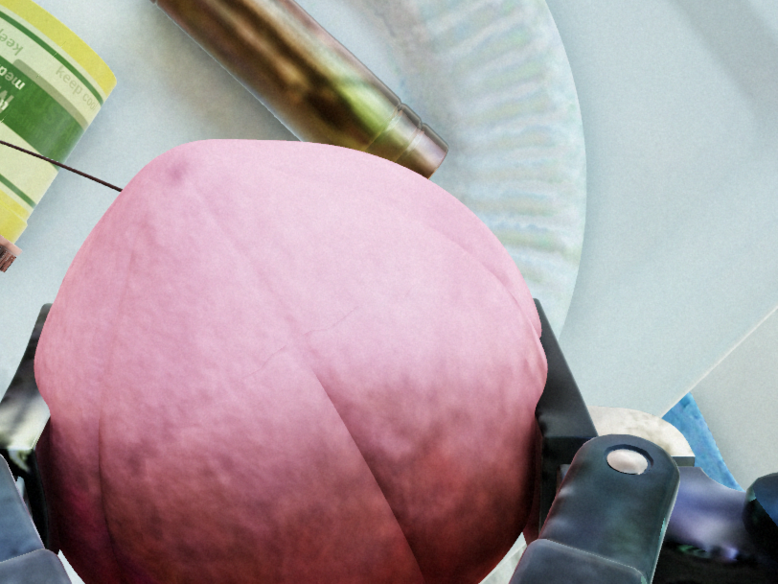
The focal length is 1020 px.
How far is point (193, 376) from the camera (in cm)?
12.1
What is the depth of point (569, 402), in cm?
13.4
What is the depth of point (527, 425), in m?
0.131
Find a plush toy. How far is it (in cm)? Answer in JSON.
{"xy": [207, 406], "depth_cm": 12.0}
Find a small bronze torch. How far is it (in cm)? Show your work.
Location: (321, 78)
Edge pixels: (257, 98), (324, 27)
Apparent size = √((324 - 257)² + (98 - 27)²) = 98 px
Actual size ≈ 2.5 cm
Depth = focal length × actual size / apparent size = 1020 × 2.5 / 98 = 26.0 cm
